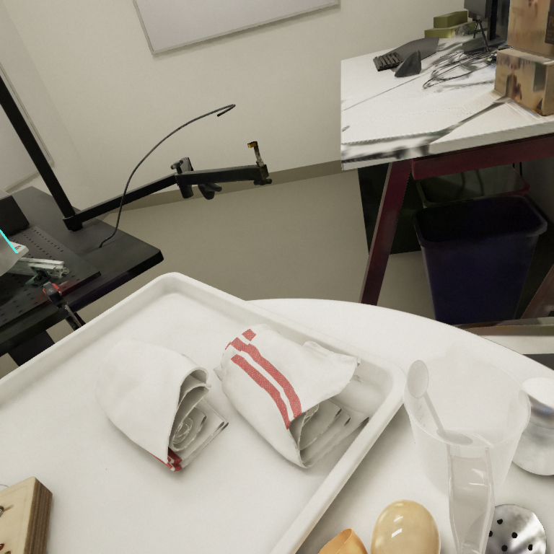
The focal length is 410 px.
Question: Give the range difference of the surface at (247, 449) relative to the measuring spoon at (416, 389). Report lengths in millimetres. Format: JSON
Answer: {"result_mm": 76}

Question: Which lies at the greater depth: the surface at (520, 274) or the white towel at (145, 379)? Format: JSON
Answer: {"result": "surface at (520, 274)"}

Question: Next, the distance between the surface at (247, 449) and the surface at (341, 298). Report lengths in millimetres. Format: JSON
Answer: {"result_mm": 1391}

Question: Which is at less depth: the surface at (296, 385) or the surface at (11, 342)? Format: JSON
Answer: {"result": "surface at (296, 385)"}

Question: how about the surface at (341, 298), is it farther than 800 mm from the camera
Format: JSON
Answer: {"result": true}

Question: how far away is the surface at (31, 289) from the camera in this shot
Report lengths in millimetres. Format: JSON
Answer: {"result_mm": 750}

